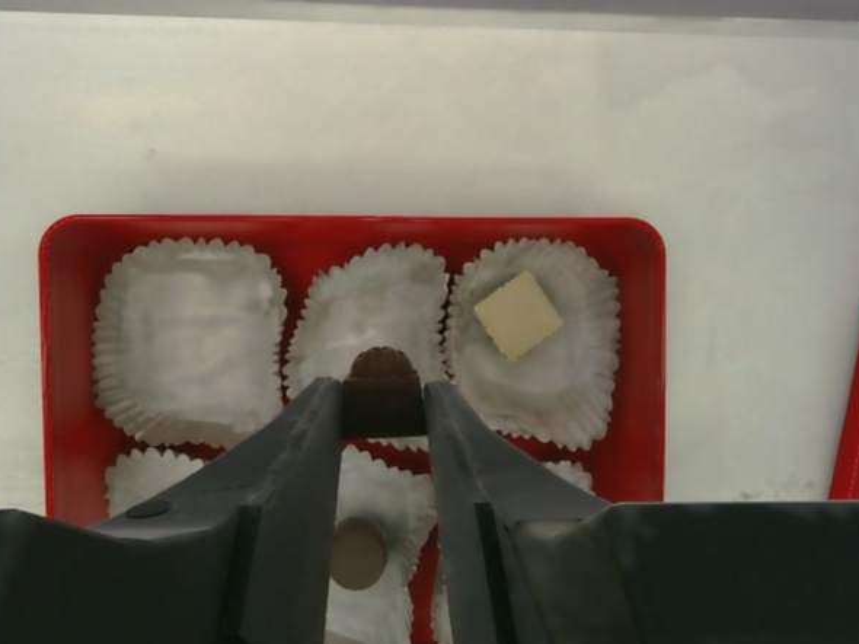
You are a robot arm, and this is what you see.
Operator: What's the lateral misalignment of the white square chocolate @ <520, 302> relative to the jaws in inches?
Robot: 2.1 inches to the right
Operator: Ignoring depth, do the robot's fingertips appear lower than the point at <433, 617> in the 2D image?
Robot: no
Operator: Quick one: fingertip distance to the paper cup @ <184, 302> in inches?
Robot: 5.2 inches
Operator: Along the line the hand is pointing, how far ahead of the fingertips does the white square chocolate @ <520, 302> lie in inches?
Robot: 3.0 inches
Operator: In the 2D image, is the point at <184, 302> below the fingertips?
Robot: no
